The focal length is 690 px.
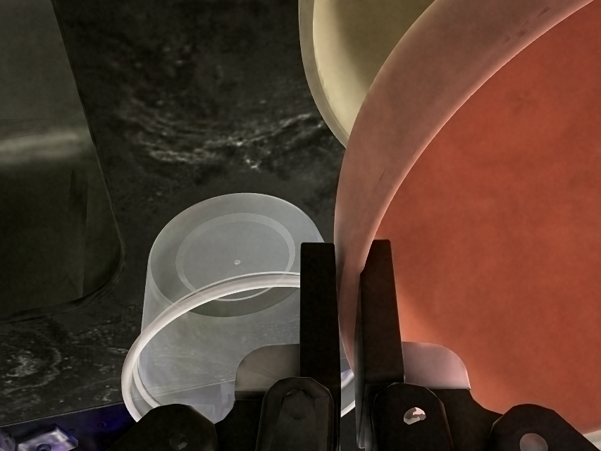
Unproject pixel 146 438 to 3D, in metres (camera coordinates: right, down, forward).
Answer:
(-0.024, 0.033, 0.106)

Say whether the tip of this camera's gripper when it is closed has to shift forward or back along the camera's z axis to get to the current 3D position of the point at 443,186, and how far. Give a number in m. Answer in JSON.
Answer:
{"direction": "forward", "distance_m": 0.065}

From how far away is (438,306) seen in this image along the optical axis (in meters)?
0.212

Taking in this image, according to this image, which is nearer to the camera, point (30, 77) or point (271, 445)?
point (271, 445)

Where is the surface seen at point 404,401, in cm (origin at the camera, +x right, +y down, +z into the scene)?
(1.7, 2.8, 11.1)

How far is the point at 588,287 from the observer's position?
22.3 cm

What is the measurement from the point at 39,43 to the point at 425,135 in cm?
35.6

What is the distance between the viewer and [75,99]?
0.440 meters

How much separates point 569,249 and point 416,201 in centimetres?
5.8

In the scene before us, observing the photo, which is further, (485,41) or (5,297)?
(5,297)

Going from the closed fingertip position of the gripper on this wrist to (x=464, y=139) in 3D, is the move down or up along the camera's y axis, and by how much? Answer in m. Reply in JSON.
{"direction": "up", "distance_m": 0.037}

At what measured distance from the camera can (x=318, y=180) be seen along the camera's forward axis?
33.9 cm

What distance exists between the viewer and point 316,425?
108mm

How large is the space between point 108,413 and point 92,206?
25.9 centimetres

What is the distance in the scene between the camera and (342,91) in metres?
0.250

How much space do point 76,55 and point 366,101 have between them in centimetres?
16.4

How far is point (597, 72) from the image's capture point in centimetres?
20.5

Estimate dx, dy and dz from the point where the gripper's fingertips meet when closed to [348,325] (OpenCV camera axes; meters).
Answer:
(0.000, 0.010, -0.006)

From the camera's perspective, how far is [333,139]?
32.5 centimetres

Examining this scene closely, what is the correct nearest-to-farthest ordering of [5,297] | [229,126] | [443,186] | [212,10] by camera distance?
[443,186] → [212,10] → [229,126] → [5,297]

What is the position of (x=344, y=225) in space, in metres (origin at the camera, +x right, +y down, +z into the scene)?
(0.009, 0.000, 0.141)

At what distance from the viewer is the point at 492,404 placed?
7.92 inches

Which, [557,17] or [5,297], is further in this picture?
[5,297]

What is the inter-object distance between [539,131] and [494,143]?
1.5cm

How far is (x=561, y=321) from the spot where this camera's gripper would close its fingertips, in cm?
10.4

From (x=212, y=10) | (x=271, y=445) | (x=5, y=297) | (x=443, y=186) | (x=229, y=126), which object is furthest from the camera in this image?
(x=5, y=297)

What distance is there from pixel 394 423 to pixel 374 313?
2.5 cm
